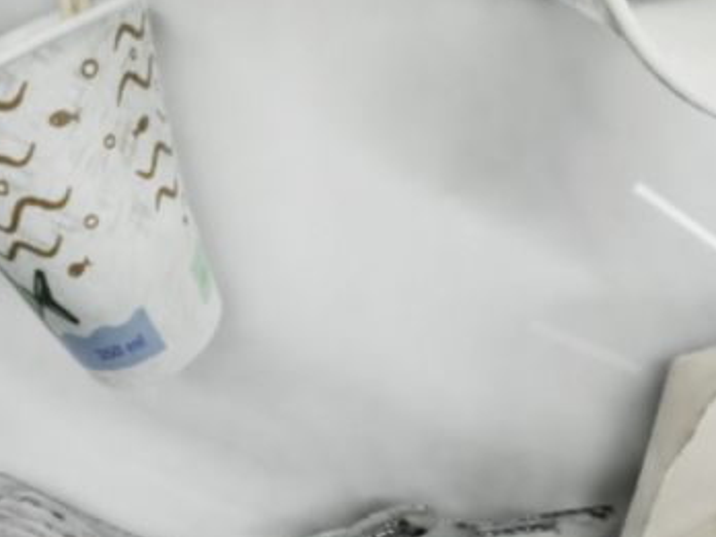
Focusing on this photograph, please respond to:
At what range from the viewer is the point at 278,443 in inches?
11.05

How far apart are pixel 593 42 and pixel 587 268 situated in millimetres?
96

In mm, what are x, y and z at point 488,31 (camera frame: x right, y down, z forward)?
(42, -82, 183)

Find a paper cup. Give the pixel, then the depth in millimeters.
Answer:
[42,124], 127 millimeters

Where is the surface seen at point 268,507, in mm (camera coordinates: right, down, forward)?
(-57, 133, 307)

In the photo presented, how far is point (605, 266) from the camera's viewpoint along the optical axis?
22.9cm

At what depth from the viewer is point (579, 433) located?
0.280 m

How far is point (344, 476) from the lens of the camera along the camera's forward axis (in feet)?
0.962

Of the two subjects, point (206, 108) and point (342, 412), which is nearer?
point (206, 108)

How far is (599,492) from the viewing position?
0.309 m

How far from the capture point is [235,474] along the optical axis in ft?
0.963

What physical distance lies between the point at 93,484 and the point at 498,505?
0.238 metres

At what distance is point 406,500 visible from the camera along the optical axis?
0.305 metres

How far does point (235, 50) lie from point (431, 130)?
7.6 cm

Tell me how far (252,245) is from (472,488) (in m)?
0.181

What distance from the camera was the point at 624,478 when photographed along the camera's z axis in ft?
0.994

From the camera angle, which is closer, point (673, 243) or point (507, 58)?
point (507, 58)
